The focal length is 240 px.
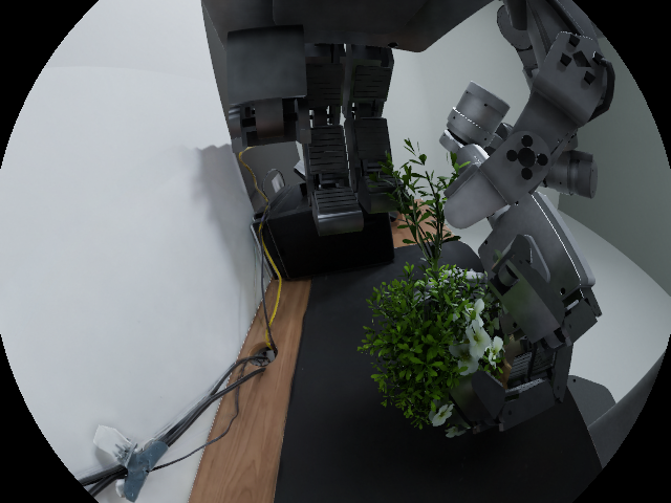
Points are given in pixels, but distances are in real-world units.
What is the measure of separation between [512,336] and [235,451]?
37.7cm

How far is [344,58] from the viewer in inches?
3.86

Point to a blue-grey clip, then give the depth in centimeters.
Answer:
[160,449], 12.2 centimeters

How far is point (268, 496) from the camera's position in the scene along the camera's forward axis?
16.0 cm

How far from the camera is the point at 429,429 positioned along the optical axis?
204 mm

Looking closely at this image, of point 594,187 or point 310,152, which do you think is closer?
point 310,152

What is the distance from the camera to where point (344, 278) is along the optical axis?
51.2cm

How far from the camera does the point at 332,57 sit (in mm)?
104

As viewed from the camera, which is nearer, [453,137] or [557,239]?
[557,239]

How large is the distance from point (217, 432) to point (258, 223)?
409 millimetres

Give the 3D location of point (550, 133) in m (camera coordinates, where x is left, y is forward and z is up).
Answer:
(-0.067, 0.046, 0.037)

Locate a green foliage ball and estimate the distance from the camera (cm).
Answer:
(419,332), 12.1 cm

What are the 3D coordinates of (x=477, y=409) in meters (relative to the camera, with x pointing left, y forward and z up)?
(-0.076, 0.091, -0.084)

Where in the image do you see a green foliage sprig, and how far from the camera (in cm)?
(434, 250), 12.3 cm

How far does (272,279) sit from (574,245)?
58.6 cm

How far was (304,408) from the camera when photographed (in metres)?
0.27

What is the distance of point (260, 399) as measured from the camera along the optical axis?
0.29 metres

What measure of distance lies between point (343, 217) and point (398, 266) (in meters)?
0.41

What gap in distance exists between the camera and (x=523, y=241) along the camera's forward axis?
124 mm

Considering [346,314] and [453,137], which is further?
[346,314]
